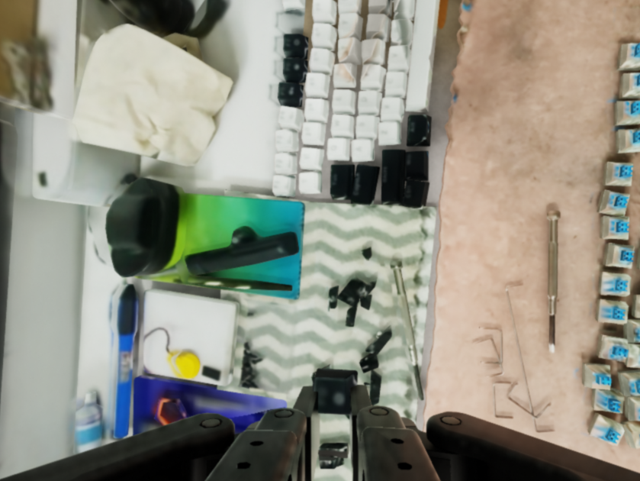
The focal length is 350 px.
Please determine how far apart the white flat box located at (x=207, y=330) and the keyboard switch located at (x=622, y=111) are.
Approx. 317 millimeters

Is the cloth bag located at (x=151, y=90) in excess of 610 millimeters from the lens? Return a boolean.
False

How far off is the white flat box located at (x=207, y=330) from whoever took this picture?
Approx. 272 millimeters

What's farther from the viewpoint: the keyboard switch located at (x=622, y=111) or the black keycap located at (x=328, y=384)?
The keyboard switch

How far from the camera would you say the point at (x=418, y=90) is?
Approx. 241 millimeters

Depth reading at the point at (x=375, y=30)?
Approx. 247 millimeters

